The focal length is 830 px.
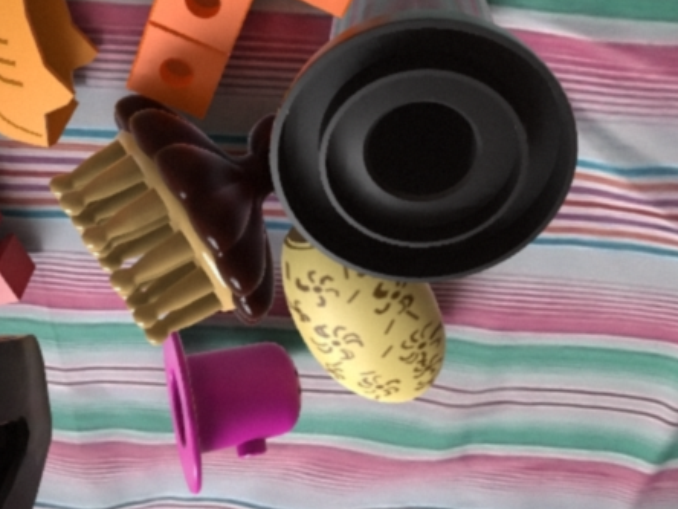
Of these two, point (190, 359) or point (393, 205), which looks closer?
point (393, 205)

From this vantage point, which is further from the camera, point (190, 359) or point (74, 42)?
point (190, 359)

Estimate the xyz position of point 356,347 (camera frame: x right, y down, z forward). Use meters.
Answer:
(0.005, 0.028, 0.253)

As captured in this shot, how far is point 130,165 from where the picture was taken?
20.0 cm

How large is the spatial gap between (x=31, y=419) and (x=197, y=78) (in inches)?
4.99

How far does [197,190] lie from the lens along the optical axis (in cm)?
19.2

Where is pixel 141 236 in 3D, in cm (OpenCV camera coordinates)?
(-5.1, -0.5, 21.7)

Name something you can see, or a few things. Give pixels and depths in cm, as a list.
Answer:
- orange linking cubes (193, 74): 21.0 cm
- brown scalp massage brush (209, 268): 20.0 cm
- magenta toy (214, 407): 26.6 cm
- black gray container (405, 173): 18.2 cm

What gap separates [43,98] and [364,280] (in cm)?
9.7

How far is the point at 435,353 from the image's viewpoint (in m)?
0.263

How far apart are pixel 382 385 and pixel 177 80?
116 mm

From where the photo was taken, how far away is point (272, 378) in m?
0.273

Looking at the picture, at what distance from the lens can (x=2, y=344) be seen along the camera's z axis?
0.086 metres

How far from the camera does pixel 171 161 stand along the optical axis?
7.48 inches

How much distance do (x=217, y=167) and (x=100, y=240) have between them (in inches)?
1.24

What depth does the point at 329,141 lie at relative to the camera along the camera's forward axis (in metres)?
0.168

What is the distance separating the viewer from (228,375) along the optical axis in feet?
0.886

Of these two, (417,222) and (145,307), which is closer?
(417,222)
